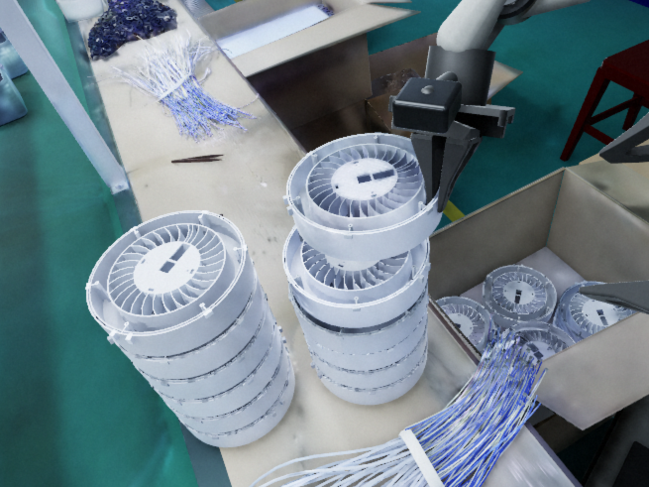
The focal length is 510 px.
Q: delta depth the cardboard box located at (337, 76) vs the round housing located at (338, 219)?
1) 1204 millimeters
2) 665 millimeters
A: 1
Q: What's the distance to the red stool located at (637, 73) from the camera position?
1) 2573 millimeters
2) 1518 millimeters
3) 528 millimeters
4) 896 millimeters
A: 2
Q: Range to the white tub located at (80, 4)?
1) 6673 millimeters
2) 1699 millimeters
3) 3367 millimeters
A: 2
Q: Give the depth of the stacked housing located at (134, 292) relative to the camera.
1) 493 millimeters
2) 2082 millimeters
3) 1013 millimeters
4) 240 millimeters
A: 1
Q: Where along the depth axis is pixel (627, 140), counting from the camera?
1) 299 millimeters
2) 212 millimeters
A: 1
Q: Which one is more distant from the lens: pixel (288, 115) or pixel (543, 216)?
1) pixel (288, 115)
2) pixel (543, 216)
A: 1
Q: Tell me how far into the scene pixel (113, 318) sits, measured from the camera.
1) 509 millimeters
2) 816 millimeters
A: 1
